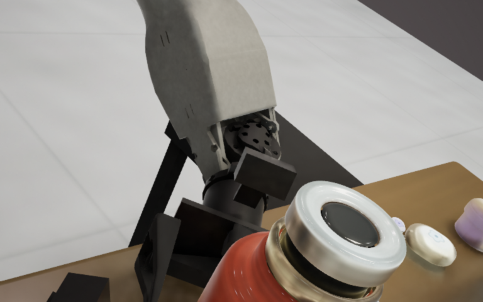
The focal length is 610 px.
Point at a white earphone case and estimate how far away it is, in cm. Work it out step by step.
Pixel: (426, 241)
Endpoints: (407, 229), (453, 260)
Span in the image = √((453 − 407)² + (260 − 229)²) = 55 px
Actual span ≈ 6.5 cm
Distance = focal length × actual span / span in the image = 610 × 6.5 / 55 = 72.1 cm
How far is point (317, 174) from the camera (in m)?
1.02
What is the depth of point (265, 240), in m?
0.27
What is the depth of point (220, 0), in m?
0.61
